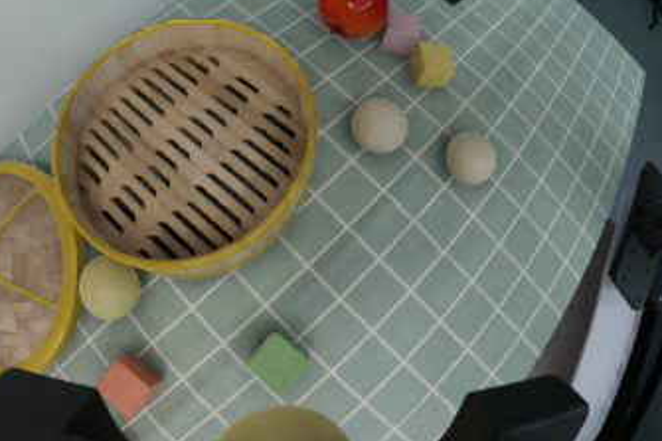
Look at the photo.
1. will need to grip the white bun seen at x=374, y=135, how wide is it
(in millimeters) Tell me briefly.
48 mm
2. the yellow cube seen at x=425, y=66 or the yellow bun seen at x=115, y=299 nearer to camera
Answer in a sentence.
It looks like the yellow bun is nearer.
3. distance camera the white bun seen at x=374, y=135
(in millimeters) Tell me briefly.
Roughly 305 mm.
